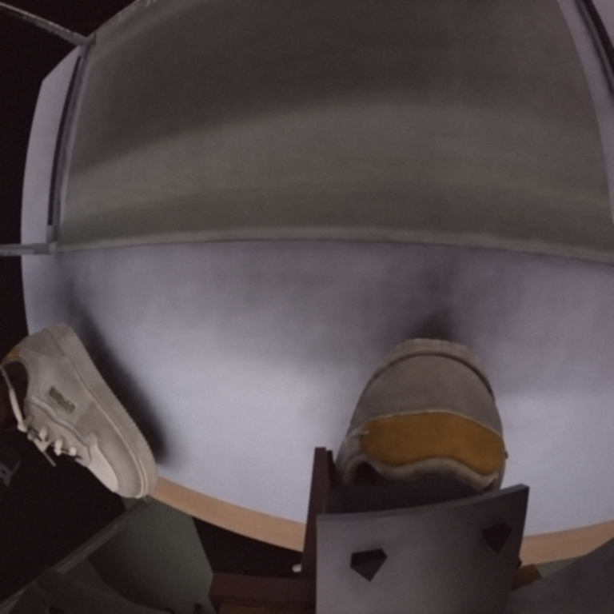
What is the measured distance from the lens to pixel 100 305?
228mm

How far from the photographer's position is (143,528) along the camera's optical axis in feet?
4.281

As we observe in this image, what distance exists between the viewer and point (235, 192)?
165 mm

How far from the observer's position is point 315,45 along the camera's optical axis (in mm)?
140

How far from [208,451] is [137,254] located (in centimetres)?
15.6

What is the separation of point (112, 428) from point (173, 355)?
7.4 centimetres

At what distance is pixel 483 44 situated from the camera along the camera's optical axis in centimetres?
10.9

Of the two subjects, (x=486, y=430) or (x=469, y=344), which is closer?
(x=486, y=430)

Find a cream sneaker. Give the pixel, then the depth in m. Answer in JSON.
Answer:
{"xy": [59, 364], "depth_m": 0.177}

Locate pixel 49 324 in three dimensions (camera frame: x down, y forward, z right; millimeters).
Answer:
(20, 272, -298)

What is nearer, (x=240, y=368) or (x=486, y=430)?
(x=486, y=430)

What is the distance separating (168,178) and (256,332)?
119mm

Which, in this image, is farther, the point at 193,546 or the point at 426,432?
the point at 193,546

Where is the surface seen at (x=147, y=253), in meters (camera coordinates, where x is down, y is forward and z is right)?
(-0.039, 0.200, -0.114)

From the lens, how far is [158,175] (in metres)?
0.185

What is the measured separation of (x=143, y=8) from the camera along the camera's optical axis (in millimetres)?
169

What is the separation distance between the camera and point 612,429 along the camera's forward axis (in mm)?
114

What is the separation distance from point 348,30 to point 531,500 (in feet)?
1.032
